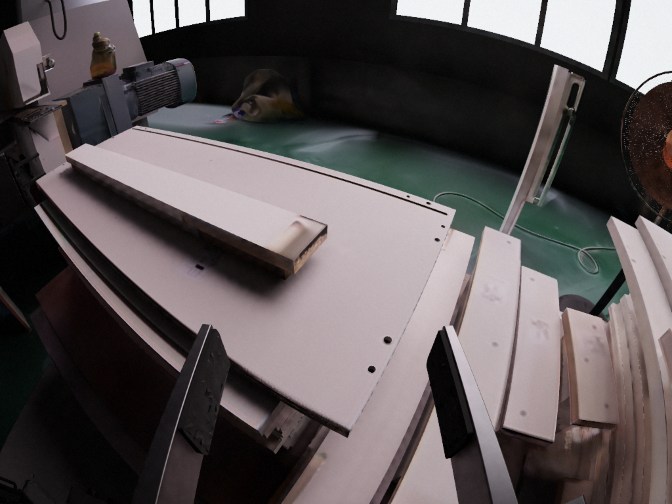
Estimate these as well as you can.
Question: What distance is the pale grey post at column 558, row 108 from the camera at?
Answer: 0.54 m

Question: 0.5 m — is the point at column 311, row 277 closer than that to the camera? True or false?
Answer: true

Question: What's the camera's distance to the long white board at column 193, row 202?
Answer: 0.34 m

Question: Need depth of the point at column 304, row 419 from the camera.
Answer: 0.38 m

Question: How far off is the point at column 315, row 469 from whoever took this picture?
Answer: 0.28 m

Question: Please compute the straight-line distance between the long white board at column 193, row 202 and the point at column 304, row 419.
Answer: 0.32 m

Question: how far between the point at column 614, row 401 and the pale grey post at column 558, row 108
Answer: 0.63 m

